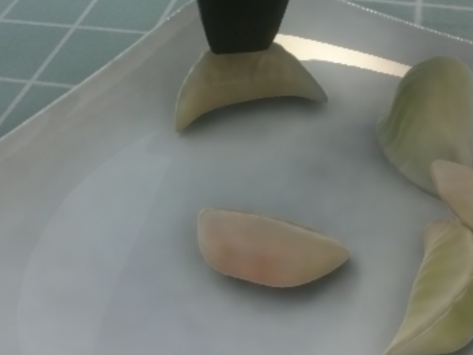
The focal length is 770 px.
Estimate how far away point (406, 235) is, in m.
0.238
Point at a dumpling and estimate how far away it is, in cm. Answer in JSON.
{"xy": [208, 91], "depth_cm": 28.1}
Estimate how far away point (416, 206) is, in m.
0.248
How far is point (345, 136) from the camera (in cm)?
27.8
